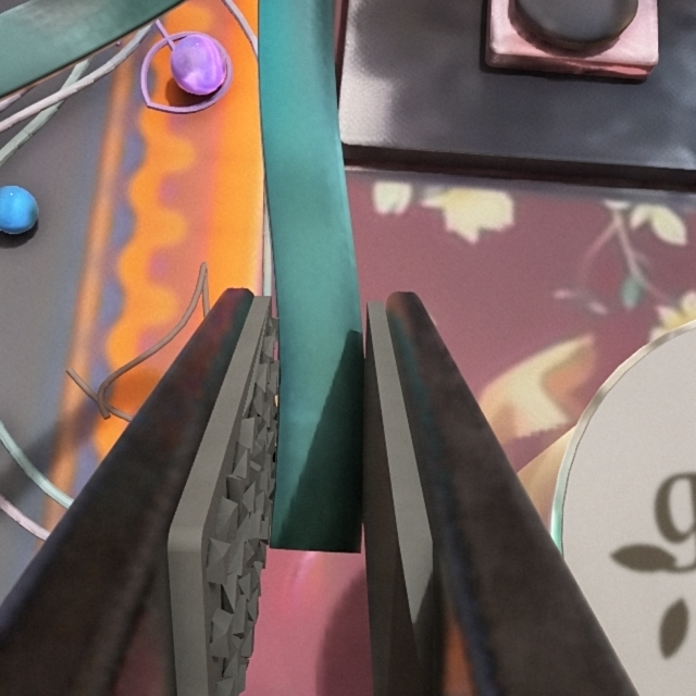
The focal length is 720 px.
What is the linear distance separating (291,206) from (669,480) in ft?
0.256

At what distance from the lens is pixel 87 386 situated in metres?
0.246

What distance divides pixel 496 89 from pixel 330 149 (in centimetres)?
19.0

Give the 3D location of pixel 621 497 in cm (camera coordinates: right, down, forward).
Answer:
(4.6, 2.5, 12.0)

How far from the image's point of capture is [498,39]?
0.262 metres

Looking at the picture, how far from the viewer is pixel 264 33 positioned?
0.103 meters

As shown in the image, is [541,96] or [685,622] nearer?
[685,622]

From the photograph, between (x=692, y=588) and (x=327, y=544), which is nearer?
(x=327, y=544)

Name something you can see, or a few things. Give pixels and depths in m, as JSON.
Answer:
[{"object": "purple bead", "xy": [194, 65], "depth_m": 0.260}, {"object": "thin cable", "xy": [46, 102], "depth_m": 0.264}, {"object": "pale green cable", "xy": [25, 468], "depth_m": 0.238}]

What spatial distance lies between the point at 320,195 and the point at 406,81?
19.1cm

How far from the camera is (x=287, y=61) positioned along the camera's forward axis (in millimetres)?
101

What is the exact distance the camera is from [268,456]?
0.259ft

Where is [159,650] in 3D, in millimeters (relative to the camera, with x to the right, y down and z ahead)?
(-11, 17, 41)

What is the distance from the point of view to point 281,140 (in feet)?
0.319

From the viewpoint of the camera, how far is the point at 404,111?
26.5 cm

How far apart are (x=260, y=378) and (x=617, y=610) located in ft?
0.258

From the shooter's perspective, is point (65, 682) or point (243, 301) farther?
point (243, 301)

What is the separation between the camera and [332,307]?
0.092m
